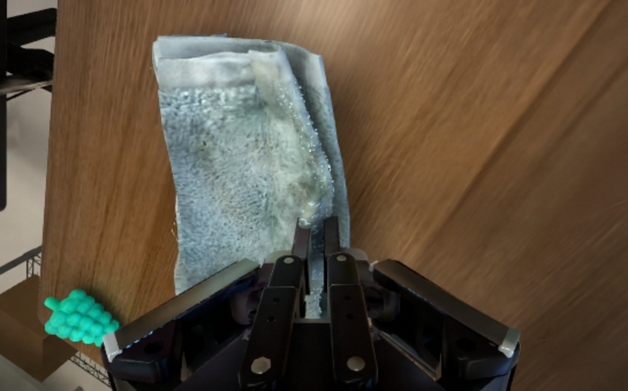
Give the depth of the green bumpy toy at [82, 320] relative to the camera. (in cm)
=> 36.6 cm
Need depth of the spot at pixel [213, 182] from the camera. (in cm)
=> 21.7 cm
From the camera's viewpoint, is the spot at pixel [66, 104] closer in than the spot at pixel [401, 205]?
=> no
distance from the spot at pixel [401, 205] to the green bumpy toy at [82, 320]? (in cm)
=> 30.7 cm
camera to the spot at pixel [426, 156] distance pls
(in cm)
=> 22.0 cm
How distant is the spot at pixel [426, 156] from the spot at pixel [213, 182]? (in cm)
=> 11.8 cm
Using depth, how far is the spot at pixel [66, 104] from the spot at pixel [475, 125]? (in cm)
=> 28.7 cm
